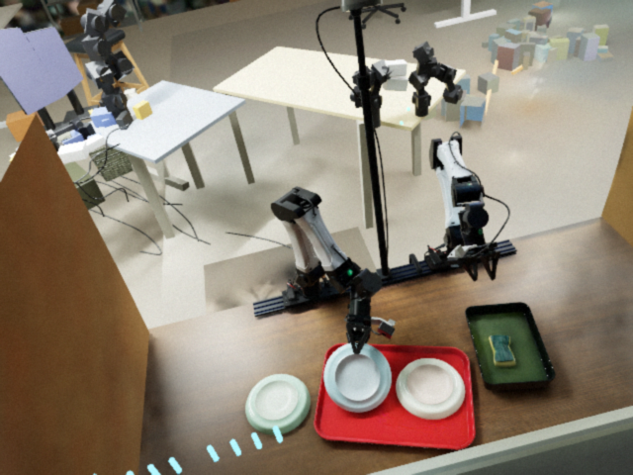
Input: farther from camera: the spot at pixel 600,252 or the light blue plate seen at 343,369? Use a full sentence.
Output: Comparing the light blue plate seen at 343,369 and the spot at pixel 600,252, the more distant object is the spot at pixel 600,252.
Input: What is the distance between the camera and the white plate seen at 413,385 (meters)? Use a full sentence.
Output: Relative to the camera, the white plate seen at 413,385 sits at a depth of 1.37m.
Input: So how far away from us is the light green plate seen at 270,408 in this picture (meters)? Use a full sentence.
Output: In camera coordinates, the light green plate seen at 270,408 has a depth of 1.39m.
